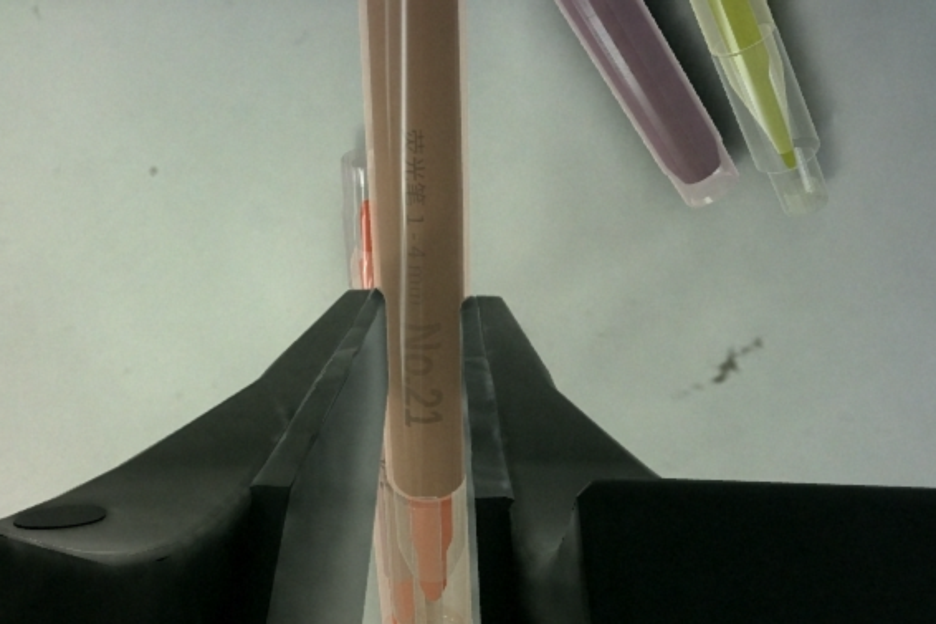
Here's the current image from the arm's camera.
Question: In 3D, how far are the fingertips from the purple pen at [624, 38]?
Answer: The purple pen at [624, 38] is 6.4 centimeters away.

